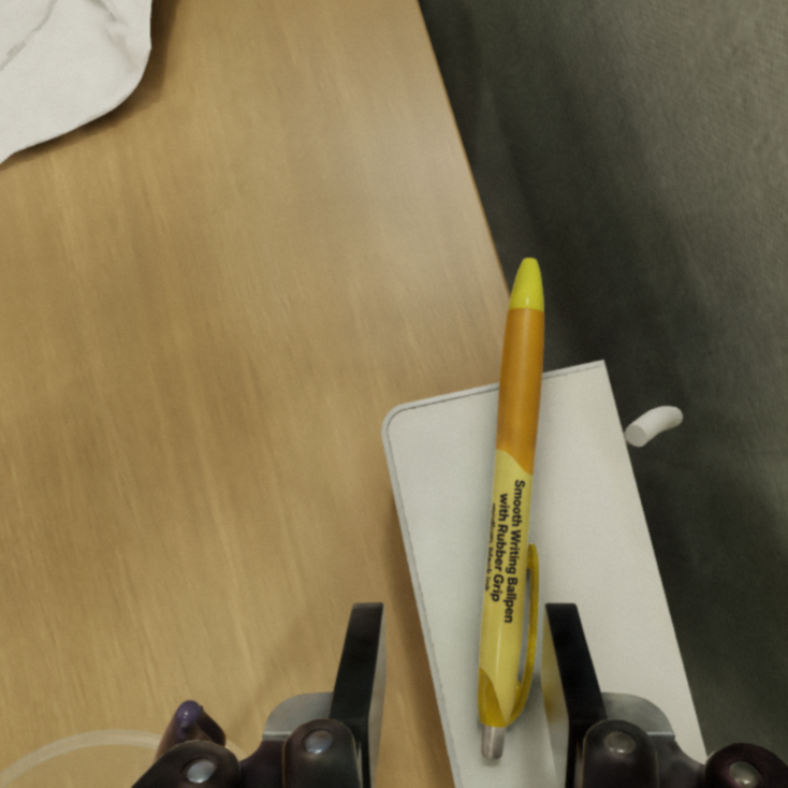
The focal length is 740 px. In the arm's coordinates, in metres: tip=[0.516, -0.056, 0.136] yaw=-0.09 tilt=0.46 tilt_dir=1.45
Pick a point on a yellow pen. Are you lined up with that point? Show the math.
Yellow pen: pixel (505, 559)
Spot straight below the gripper: (457, 607)
Offset right in the picture ≈ 0.012 m
Offset up in the picture ≈ 0.014 m
Picture right, in the arm's axes = (cos(yaw), sin(yaw)) = (cos(-0.09), sin(-0.09)) = (0.996, -0.090)
Picture up, in the arm's axes = (-sin(yaw), cos(yaw)) = (0.090, 0.996)
Move = offset right × picture right + offset up × picture up = 0.012 × (0.996, -0.090) + 0.014 × (0.090, 0.996) = (0.013, 0.013) m
Target = tip + move = (0.516, -0.056) + (0.013, 0.013) = (0.529, -0.043) m
Length of the move = √(0.013² + 0.013²) = 0.018 m
Lined up (within 0.02 m)? 0.018 < 0.02, so yes
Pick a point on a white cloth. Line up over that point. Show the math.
White cloth: pixel (13, 20)
Spot straight below the gripper: (457, 607)
Offset right in the picture ≈ -0.191 m
Offset up in the picture ≈ 0.236 m
Picture right, in the arm's axes = (cos(yaw), sin(yaw)) = (cos(-0.09), sin(-0.09)) = (0.996, -0.090)
Picture up, in the arm's axes = (-sin(yaw), cos(yaw)) = (0.090, 0.996)
Move = offset right × picture right + offset up × picture up = -0.191 × (0.996, -0.090) + 0.236 × (0.090, 0.996) = (-0.169, 0.252) m
Target = tip + move = (0.516, -0.056) + (-0.169, 0.252) = (0.347, 0.196) m
Length of the move = √((-0.169)² + 0.252²) = 0.303 m
Already lined up (within 0.02 m)? 0.303 ≥ 0.02, so no
